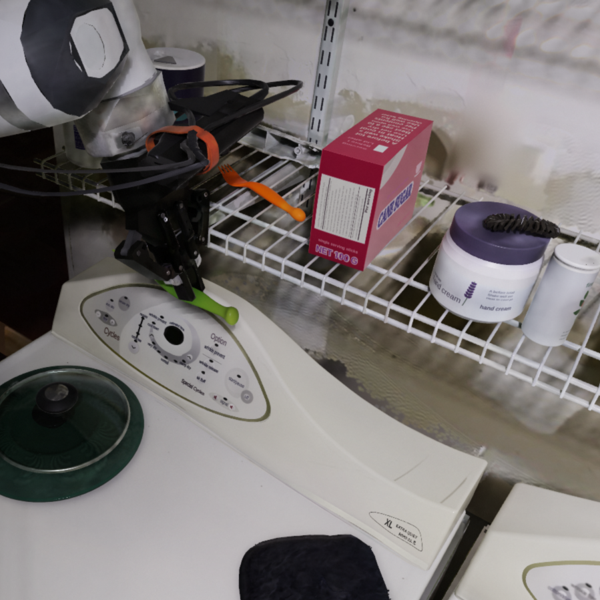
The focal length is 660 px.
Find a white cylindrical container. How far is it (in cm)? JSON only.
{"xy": [564, 281], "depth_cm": 58.2}
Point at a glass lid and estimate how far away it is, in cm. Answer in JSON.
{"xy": [76, 422], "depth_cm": 86.3}
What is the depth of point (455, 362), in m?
1.048
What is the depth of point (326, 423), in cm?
83.7
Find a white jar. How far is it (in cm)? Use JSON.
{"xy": [498, 300], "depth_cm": 62.7}
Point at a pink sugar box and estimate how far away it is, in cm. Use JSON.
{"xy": [356, 227], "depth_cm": 68.0}
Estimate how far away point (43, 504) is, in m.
0.820
